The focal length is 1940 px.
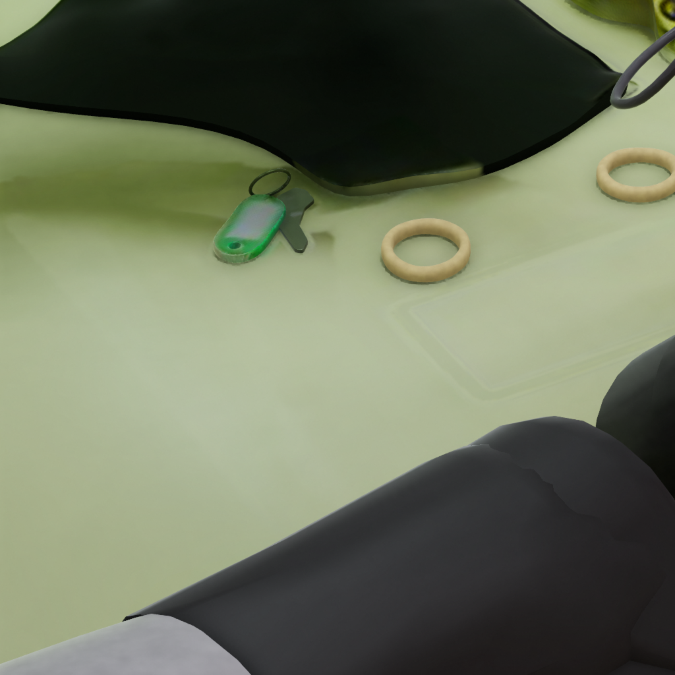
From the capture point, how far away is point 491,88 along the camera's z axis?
2.938 feet

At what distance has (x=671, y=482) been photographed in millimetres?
462

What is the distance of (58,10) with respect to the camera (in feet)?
3.30

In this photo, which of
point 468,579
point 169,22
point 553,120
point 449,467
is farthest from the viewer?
point 169,22

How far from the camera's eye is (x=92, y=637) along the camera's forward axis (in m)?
0.37

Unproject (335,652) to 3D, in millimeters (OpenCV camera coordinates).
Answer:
(0, 61, 375)

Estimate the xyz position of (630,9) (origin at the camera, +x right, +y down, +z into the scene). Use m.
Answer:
(0.146, -0.163, 0.964)

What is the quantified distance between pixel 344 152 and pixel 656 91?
0.35 m

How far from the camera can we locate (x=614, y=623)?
0.40m

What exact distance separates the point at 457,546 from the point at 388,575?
1.7 cm

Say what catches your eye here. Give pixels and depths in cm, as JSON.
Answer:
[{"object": "green key tag", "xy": [254, 219], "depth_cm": 84.2}, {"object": "beige ring", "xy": [388, 252], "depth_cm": 80.9}]

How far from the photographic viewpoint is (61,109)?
0.94 m

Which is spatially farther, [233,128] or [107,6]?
[107,6]

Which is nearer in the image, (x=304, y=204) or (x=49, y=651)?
(x=49, y=651)

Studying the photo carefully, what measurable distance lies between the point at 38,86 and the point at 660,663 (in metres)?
0.61

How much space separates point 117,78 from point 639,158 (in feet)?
0.85

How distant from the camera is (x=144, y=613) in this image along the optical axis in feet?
1.26

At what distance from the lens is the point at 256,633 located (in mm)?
375
